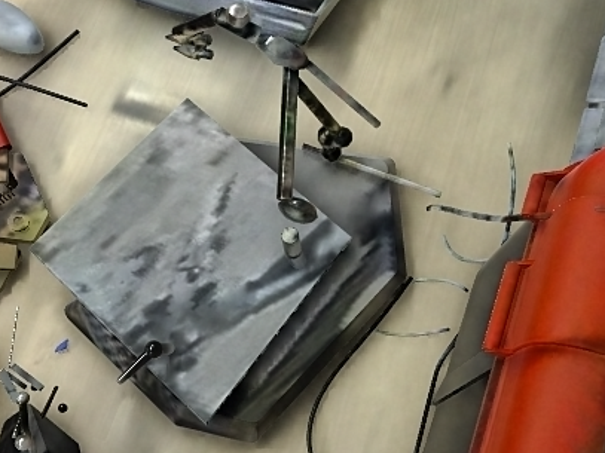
<question>Could you tell me how far apart the mottled grey slab located at column 189, row 193 and the crimping pliers located at column 18, row 222 really are?</question>
<answer>Roughly 11.2 centimeters.</answer>
<question>Say the depth of the crimping pliers located at column 18, row 222.</question>
<answer>It's 59.0 centimeters away.</answer>
<question>From the pale grey crescent located at column 0, row 18, how far is pixel column 303, row 303?</question>
<answer>Approximately 27.3 centimeters.</answer>
<question>How far into the scene is the mottled grey slab located at column 189, row 193, counting from the camera?</question>
<answer>57.6 centimeters.</answer>
